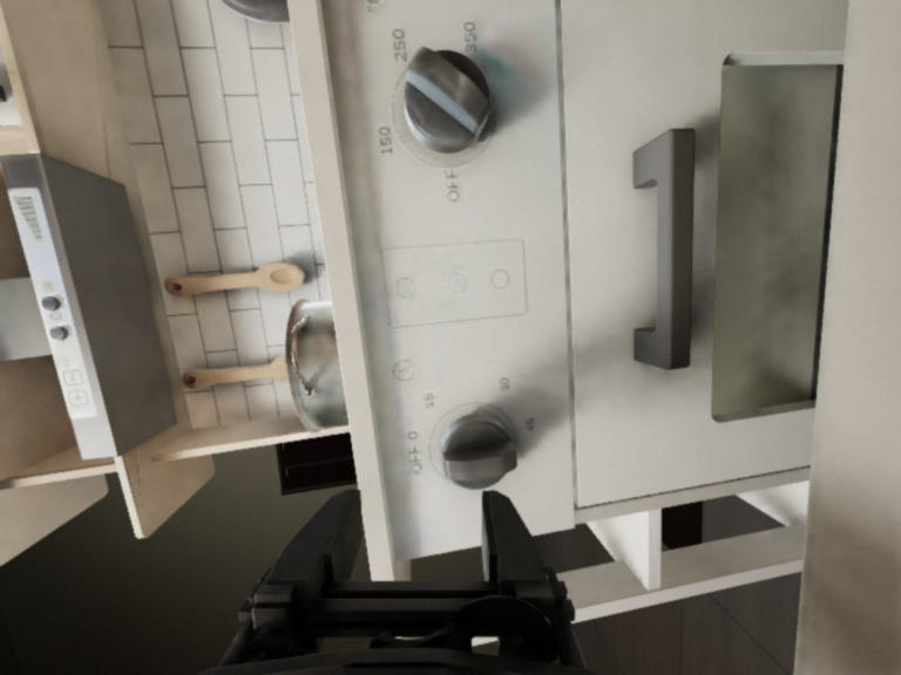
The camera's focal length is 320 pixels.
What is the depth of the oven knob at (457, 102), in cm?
14.5
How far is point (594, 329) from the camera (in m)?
0.188
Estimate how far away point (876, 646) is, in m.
0.062
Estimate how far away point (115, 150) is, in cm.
34.5
